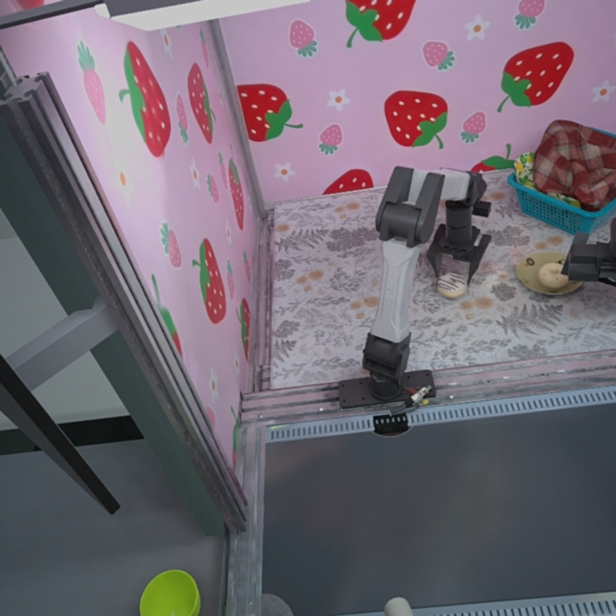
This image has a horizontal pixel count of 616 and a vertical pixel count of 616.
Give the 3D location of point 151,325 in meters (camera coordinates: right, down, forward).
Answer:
(-0.193, 0.021, 0.736)

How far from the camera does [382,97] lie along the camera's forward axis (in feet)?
5.366

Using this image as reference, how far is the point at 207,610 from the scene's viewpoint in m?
1.004

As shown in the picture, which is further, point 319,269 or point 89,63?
point 319,269

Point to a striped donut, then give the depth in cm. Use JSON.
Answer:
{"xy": [448, 281], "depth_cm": 142.6}

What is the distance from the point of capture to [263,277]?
1.655 meters

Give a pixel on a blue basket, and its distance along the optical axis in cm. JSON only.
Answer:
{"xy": [591, 219], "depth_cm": 142.3}

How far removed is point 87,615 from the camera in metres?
1.030

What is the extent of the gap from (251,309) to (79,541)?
0.685m

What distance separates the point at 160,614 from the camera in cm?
98.6

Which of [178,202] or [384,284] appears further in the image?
[384,284]

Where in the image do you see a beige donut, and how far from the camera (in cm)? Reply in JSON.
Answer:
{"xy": [551, 276], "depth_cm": 137.0}

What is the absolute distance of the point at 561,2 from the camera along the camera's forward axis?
1475mm

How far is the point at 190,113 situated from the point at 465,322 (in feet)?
2.460

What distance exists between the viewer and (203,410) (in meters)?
0.910

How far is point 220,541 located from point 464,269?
0.859 metres

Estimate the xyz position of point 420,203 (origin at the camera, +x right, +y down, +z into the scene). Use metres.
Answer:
(0.196, -0.182, 1.037)

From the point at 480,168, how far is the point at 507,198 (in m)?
0.178

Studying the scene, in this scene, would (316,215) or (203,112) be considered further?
(316,215)

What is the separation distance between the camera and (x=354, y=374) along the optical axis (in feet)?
4.288
